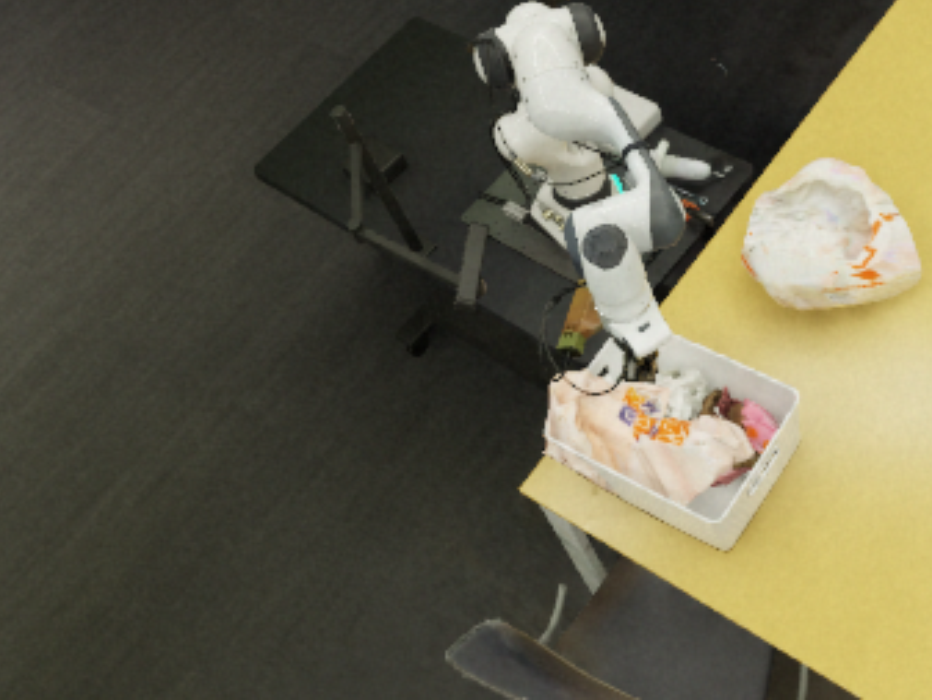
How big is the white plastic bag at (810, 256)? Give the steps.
Actual span ≈ 30.3 cm
Endpoints: (763, 286), (892, 205)
Span in pixels = sqrt((892 - 763)^2 + (286 - 205)^2) = 152 px
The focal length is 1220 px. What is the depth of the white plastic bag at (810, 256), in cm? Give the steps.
Distance = focal length * actual span / span in pixels = 1220 * 30.3 / 152 = 243.2 cm
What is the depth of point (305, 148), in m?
3.012
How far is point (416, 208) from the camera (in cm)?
281.6
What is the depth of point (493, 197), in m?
2.751
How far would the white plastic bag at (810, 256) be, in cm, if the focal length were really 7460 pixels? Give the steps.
Distance = focal length * actual span / span in pixels = 7460 * 30.3 / 152 = 1487.1 cm
